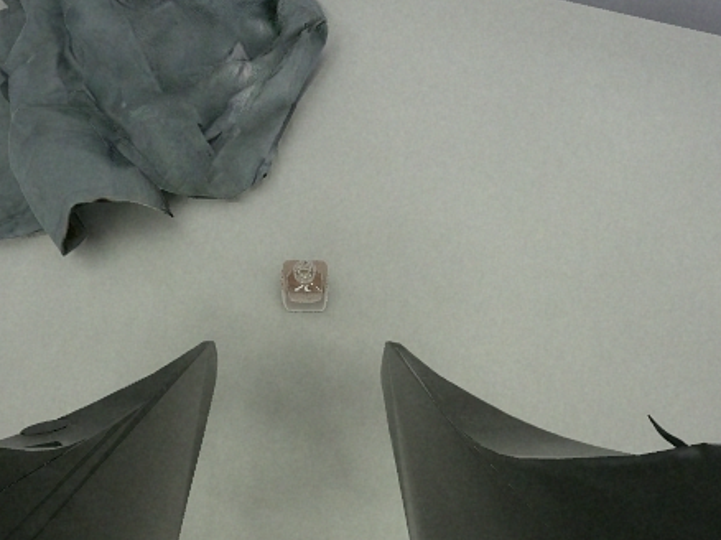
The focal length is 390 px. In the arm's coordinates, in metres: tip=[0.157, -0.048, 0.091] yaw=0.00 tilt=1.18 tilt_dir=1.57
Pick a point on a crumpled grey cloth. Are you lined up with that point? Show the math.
Crumpled grey cloth: pixel (68, 114)
Spot straight below the gripper: (304, 373)
Error right in the picture ≈ -0.130 m
Error up in the picture ≈ 0.131 m
Picture right, in the arm's axes = (cos(yaw), sin(yaw)) = (cos(0.00), sin(0.00)) = (1.000, 0.000)
Picture up, in the arm's axes = (-sin(yaw), cos(yaw)) = (0.000, 1.000)
Move = error right * picture right + error up * picture up = -0.130 * (1.000, 0.000) + 0.131 * (0.000, 1.000) = (-0.130, 0.131) m
Goal = tip + move = (0.157, -0.048) + (-0.130, 0.131) = (0.027, 0.083) m
Distance to move = sqrt((-0.130)^2 + 0.131^2) = 0.185 m
Lined up (within 0.02 m)? 0.185 >= 0.02, so no
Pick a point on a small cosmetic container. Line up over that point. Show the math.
Small cosmetic container: pixel (300, 283)
Spot straight below the gripper: (304, 373)
Error right in the picture ≈ -0.002 m
Error up in the picture ≈ 0.043 m
Picture right, in the arm's axes = (cos(yaw), sin(yaw)) = (cos(0.00), sin(0.00)) = (1.000, 0.000)
Picture up, in the arm's axes = (-sin(yaw), cos(yaw)) = (0.000, 1.000)
Move = error right * picture right + error up * picture up = -0.002 * (1.000, 0.000) + 0.043 * (0.000, 1.000) = (-0.002, 0.043) m
Goal = tip + move = (0.157, -0.048) + (-0.002, 0.043) = (0.155, -0.005) m
Distance to move = sqrt((-0.002)^2 + 0.043^2) = 0.043 m
Lined up already (within 0.02 m)? 0.043 >= 0.02, so no
